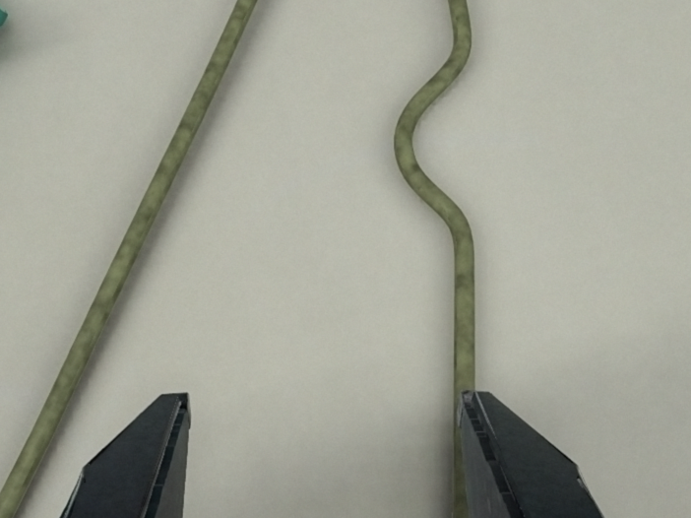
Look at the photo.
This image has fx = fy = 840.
Looking through the camera, the olive hanger located at (248,1) is about 7.1 inches away.
The camera is separated from the spot at pixel (412,480) by 6.1 inches.
Relative to the camera, the spot at pixel (502,5) sits at a depth of 7.7 inches.
The range from the camera to the spot at pixel (261,111) is 7.2 inches.
The range from the camera to the spot at pixel (167,207) is 6.8 inches.
The distance from the camera to the spot at pixel (16,13) is 7.5 inches.
